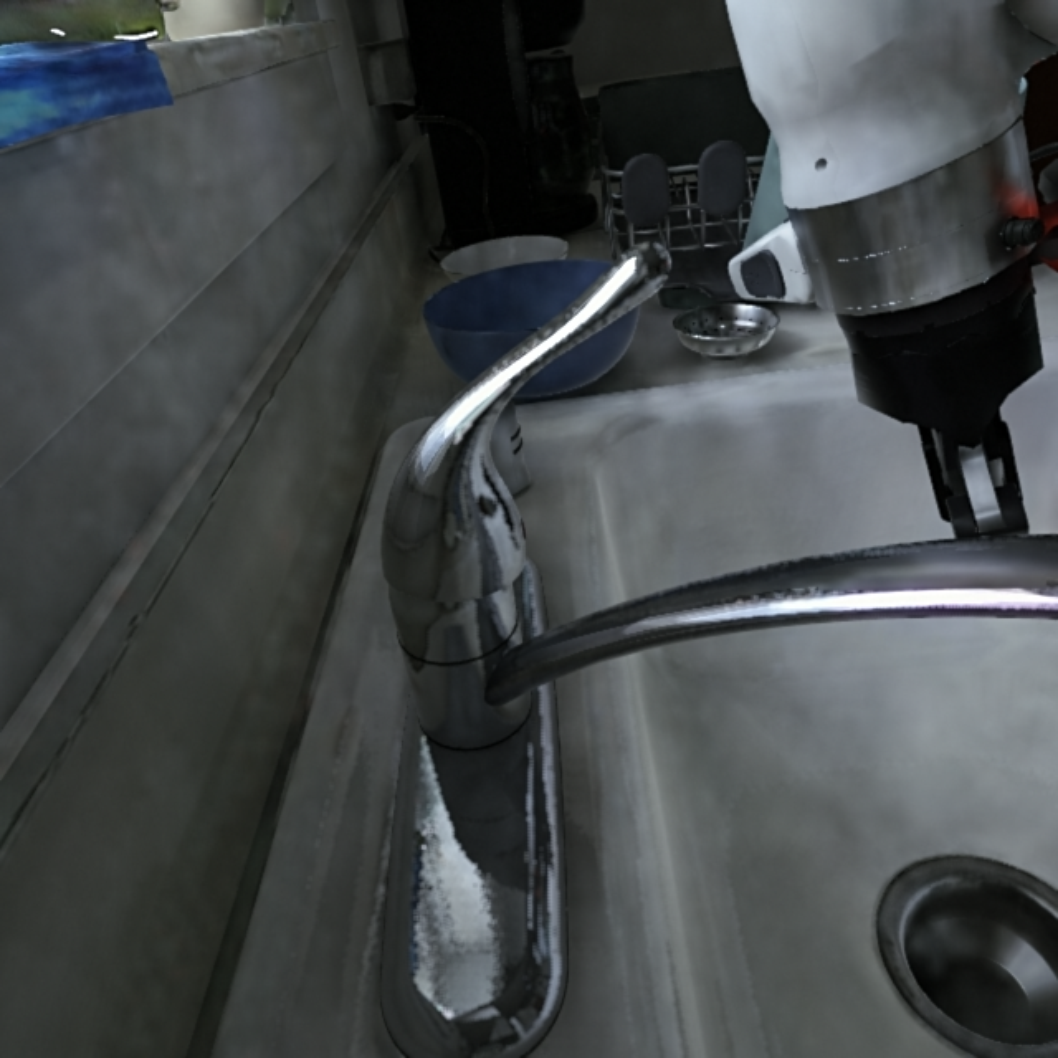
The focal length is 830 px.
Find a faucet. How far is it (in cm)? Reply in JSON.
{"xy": [490, 805], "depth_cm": 29.1}
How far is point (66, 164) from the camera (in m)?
0.281
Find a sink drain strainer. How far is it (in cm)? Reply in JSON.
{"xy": [756, 323], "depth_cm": 66.4}
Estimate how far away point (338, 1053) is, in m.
0.242
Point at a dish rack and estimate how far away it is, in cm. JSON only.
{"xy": [648, 177], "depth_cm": 67.4}
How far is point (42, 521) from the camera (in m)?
0.278
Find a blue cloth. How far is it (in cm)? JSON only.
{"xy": [45, 76], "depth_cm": 21.5}
